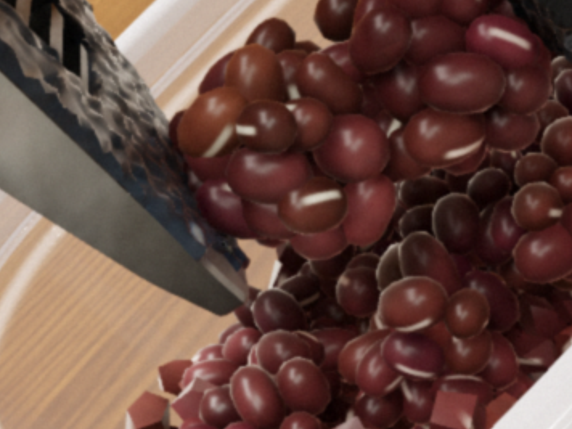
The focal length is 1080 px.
**between the spot at 299,200 and the spot at 410,232 which is further from camera**
The spot at 410,232

**Depth estimate for the spot at 423,241, please. Measure in millimetres.**
142 millimetres

**Estimate the real-world distance between the spot at 195,232 and the spot at 468,16. Measure in millimetres.**
35 millimetres

**Checking: how far is the spot at 195,232 from my camera right now, in millimetres?**
107 millimetres

**Pick the nearer of the spot at 379,145 and the spot at 402,306.**
The spot at 379,145

**How far away does the spot at 468,16 sit from the point where this was shot, in millimetres?**
108 millimetres

**How far off is the spot at 402,306 from the spot at 299,200, in millimetres?**
33 millimetres

